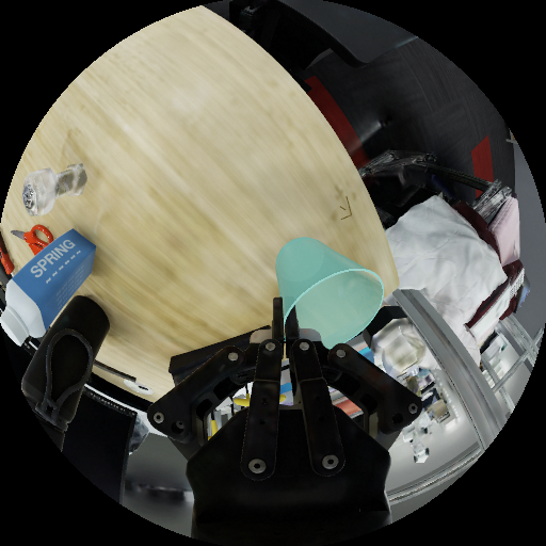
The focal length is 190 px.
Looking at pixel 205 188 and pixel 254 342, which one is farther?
pixel 205 188

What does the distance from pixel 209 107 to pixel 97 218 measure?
173 mm

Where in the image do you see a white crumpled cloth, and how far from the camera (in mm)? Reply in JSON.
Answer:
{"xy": [438, 239], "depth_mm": 349}

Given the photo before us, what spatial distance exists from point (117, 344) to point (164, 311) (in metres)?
0.17

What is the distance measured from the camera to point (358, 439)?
0.05m

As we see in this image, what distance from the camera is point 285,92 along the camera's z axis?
4.81 inches

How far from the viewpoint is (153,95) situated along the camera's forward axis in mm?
98

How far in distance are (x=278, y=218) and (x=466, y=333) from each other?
31.76 inches

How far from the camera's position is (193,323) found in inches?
10.15

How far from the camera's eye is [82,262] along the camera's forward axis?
14.1 cm

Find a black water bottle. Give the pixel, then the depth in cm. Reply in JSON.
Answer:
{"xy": [68, 339], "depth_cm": 13.2}

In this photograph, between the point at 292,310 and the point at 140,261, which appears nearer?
the point at 292,310

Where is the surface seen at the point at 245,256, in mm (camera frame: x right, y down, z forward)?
(-31, -19, 213)

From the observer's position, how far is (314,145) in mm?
157

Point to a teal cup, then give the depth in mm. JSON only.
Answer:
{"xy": [312, 272], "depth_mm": 111}

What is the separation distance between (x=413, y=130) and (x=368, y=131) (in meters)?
0.39

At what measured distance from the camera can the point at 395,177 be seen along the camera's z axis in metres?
0.91

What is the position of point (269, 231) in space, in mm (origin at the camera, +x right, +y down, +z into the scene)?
(-4, -44, 202)

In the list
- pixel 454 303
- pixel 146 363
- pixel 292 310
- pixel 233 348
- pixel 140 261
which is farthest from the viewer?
pixel 454 303

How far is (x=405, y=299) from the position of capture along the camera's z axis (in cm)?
34.1
